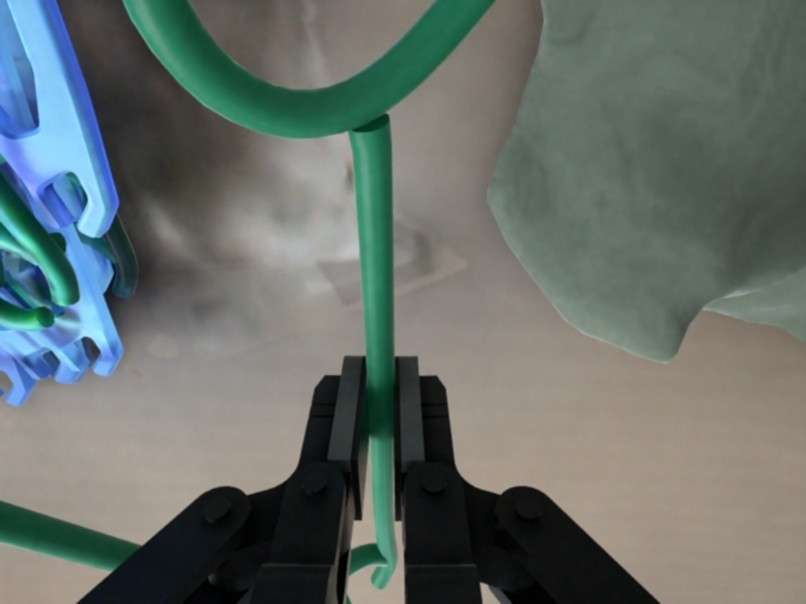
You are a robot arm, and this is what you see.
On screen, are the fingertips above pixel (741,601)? yes
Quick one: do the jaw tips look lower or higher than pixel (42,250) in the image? lower
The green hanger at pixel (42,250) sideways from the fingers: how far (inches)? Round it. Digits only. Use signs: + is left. +4
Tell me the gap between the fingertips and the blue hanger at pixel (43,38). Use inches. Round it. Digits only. 5
